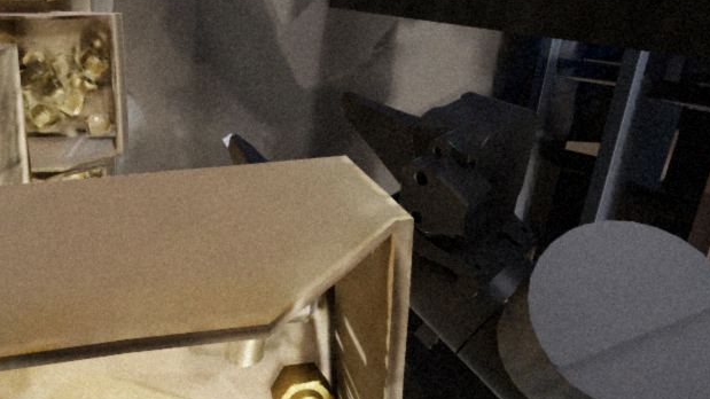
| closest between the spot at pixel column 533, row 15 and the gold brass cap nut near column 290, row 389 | gold brass cap nut near column 290, row 389 |
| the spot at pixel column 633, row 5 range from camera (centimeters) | 33.5 |
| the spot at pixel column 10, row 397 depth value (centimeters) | 19.8 |
